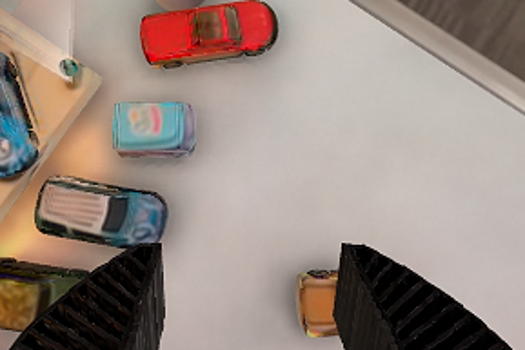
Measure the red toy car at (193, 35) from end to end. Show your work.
True size ≈ 7.3 cm
Endpoints: (141, 44), (277, 23)
Size in pixels = sqrt((277 - 141)^2 + (44 - 23)^2) = 138 px
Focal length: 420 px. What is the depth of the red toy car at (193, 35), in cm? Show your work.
Distance = focal length * true size / size in pixels = 420 * 7.3 / 138 = 22.2 cm
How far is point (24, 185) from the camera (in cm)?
22.6
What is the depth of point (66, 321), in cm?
9.5
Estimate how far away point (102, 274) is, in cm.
10.3
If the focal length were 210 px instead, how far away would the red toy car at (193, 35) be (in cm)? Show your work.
Distance = focal length * true size / size in pixels = 210 * 7.3 / 138 = 11.1 cm
